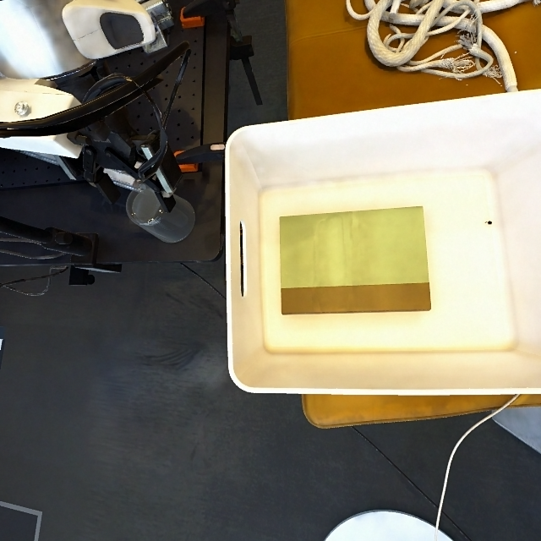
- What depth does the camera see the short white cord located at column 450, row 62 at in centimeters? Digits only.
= 45.7
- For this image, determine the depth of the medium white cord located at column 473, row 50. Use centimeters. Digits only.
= 45.8
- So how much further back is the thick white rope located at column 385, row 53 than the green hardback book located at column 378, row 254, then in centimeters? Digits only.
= 6.6
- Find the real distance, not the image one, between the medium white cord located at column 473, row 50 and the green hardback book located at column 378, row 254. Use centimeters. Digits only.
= 38.2
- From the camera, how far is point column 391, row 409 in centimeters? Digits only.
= 40.1
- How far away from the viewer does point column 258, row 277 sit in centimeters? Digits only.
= 43.6
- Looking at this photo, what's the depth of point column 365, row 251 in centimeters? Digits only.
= 40.2
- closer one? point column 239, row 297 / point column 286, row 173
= point column 239, row 297
